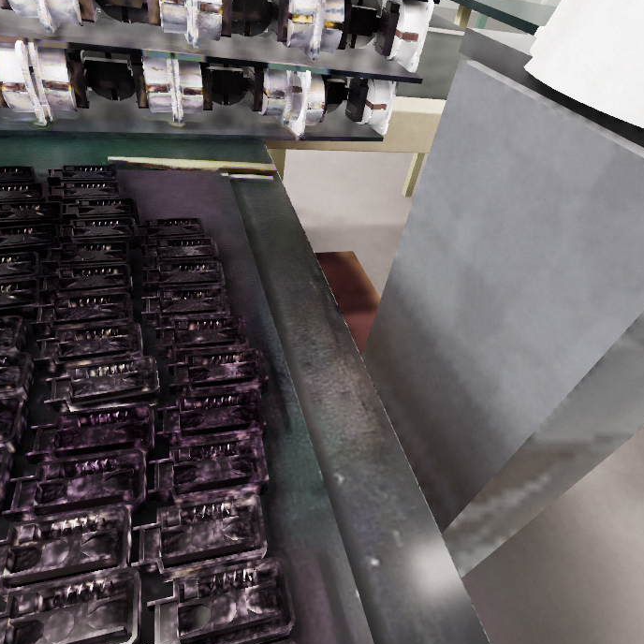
Query: camera to the surface at (453, 123) distance pls
Answer in a sentence.
Result: Relative to the camera, the surface at (453, 123) sits at a depth of 22.5 cm.
Query: Say the depth of the surface at (517, 367). Answer in a sentence.
Result: From the lens, the surface at (517, 367) is about 20.9 cm away.
Query: Is the surface at (213, 177) at a shallower depth than the surface at (517, 318)?
Result: Nope
Query: Distance of the surface at (248, 353) from the lens? Answer in a sentence.
Result: The photo places the surface at (248, 353) at a depth of 17.3 cm.
Query: Given the surface at (499, 264) and the surface at (16, 76), return the one closer to the camera. Answer in a sentence.
Result: Of the surface at (499, 264) and the surface at (16, 76), the lower depth value goes to the surface at (499, 264).
